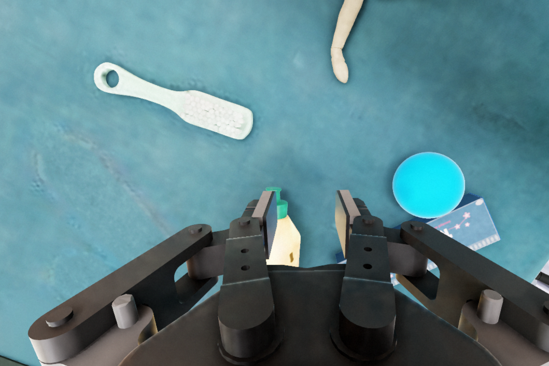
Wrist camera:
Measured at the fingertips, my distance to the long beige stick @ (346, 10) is 20.7 cm.
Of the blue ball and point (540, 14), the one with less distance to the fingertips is the blue ball.
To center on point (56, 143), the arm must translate left.
